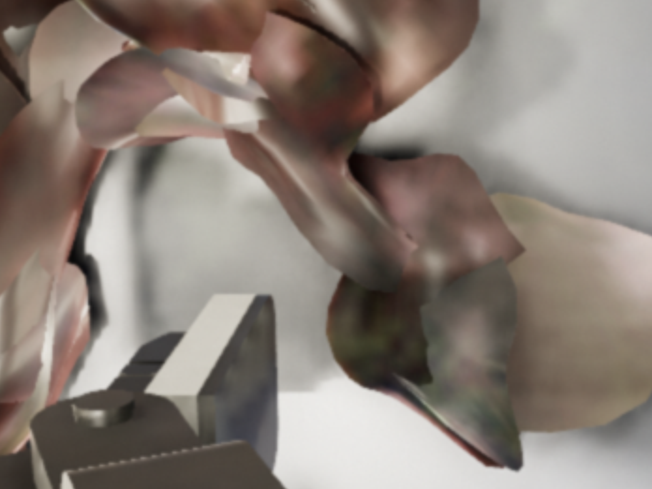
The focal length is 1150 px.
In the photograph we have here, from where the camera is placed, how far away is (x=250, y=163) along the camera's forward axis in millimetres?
145

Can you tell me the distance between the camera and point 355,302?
153 millimetres

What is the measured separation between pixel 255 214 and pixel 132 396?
0.060m

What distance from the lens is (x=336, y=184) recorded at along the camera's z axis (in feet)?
0.472

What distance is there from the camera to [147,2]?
5.19 inches

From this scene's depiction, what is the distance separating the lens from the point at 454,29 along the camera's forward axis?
141mm

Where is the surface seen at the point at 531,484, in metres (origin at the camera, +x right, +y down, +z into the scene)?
(0.029, 0.034, 0.162)

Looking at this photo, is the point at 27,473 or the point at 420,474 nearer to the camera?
the point at 27,473

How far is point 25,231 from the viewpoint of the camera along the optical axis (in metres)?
0.152

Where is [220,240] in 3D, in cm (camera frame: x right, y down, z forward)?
(-1.4, -0.1, 15.8)

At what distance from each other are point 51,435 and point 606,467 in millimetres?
90

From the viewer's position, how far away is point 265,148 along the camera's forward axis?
146 millimetres

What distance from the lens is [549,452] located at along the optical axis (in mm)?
160

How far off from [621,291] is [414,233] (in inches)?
1.11

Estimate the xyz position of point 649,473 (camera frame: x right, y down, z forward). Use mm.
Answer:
(46, 32, 159)

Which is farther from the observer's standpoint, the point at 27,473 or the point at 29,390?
the point at 29,390

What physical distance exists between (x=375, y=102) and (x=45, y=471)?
0.221 ft

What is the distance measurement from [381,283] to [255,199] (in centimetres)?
2.2

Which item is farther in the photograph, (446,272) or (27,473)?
(446,272)

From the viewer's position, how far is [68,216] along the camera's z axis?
15.4 cm

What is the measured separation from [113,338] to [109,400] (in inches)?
2.56
